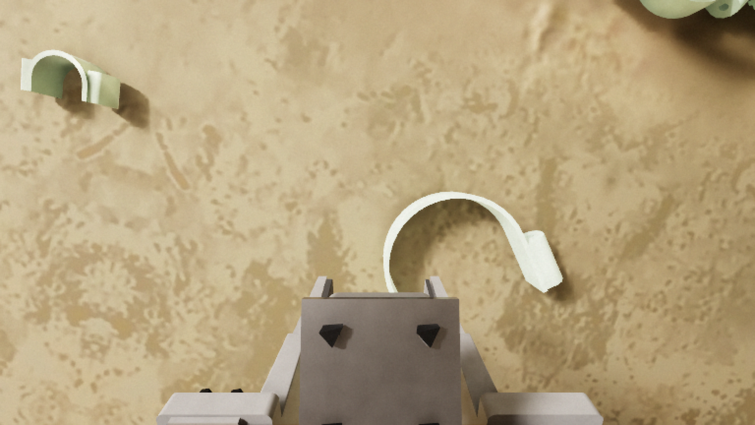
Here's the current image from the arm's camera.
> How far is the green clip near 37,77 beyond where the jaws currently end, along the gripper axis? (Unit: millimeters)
approx. 79 millimeters
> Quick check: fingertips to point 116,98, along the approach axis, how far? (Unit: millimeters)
approx. 86 millimeters
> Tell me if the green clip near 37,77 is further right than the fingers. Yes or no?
no
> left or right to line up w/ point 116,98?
left
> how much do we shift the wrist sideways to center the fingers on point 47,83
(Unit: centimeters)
21.0 centimeters left
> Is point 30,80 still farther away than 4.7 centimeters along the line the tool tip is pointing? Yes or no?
yes
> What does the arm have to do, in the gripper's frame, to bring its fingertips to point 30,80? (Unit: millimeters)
211 millimeters left, then 99 millimeters up, then 75 millimeters forward
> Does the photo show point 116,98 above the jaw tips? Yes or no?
yes
